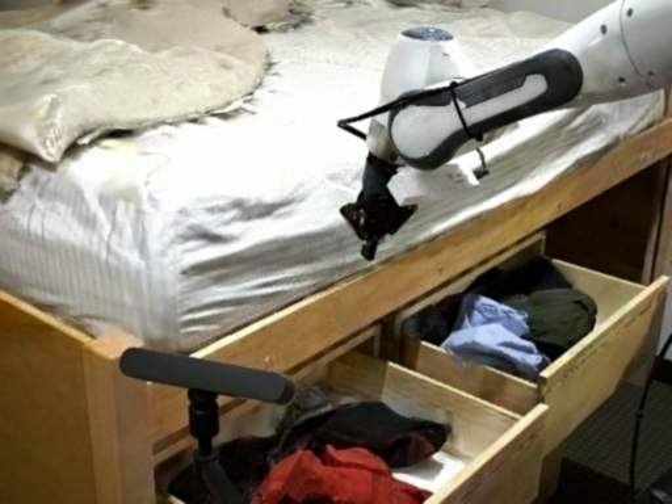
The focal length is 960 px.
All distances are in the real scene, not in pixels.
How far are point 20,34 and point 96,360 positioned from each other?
1112 mm

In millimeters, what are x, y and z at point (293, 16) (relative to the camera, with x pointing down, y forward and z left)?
(-686, 2800, 124)

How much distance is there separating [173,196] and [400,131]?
0.455 meters

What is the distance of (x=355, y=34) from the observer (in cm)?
264.3

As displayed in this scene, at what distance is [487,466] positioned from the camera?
160.3 centimetres

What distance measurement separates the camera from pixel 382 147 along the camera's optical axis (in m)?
1.300

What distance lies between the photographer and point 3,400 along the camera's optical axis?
62.58 inches

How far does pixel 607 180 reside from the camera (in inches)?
99.50

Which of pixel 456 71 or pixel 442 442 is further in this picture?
pixel 442 442

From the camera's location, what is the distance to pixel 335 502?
1566 mm

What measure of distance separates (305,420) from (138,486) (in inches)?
18.60

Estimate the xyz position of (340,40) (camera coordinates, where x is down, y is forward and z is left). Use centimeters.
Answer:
(-57.3, 260.0, -1.2)

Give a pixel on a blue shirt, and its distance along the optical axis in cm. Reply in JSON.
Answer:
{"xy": [483, 340], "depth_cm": 193.3}

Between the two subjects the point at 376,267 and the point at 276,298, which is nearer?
the point at 276,298

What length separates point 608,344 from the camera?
6.760 feet

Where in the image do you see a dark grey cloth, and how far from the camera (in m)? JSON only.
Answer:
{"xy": [306, 395], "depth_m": 1.887}

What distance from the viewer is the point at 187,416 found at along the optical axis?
1487 mm

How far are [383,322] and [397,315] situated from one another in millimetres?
38
